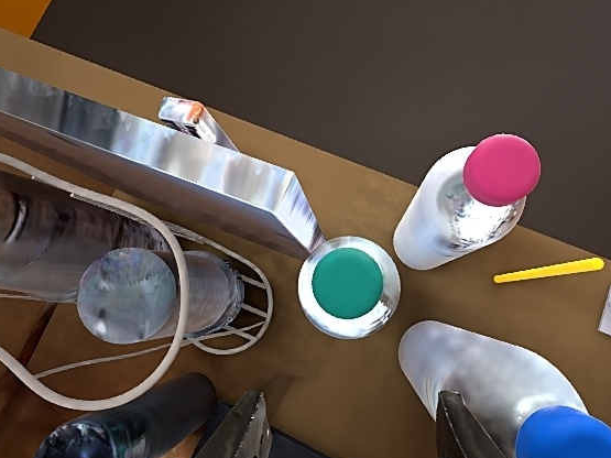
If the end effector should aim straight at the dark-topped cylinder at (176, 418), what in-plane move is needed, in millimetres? 112 mm to the left, then 141 mm down
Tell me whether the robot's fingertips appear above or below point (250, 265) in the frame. below
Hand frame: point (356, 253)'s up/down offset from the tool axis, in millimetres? 11 mm up
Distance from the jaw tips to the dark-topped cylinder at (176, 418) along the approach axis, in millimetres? 89 mm
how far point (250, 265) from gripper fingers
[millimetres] 248 mm
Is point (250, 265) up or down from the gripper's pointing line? down
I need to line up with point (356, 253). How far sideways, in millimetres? 2 mm to the right
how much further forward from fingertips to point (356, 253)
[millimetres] 57 mm
